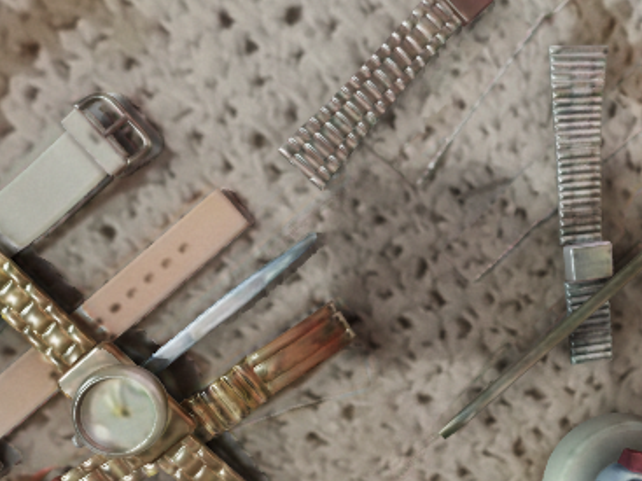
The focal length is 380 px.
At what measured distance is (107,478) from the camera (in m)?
0.129

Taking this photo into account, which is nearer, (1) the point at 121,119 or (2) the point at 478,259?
(1) the point at 121,119

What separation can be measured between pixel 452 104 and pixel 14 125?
0.496 ft

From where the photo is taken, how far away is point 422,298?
0.459 feet

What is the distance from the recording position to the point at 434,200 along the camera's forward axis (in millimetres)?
138

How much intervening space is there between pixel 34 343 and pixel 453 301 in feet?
0.479

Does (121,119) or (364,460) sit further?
(364,460)

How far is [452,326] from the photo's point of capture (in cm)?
14.2

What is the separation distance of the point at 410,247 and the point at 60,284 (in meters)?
0.125

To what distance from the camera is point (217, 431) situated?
13.0cm

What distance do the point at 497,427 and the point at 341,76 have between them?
142 millimetres

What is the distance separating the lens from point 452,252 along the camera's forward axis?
140mm

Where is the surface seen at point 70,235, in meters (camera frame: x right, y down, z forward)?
(-0.088, -0.002, 0.127)

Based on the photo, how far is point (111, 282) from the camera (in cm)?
12.6

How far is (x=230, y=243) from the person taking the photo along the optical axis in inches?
5.21

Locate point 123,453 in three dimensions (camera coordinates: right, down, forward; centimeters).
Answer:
(-6.5, 7.0, 12.0)
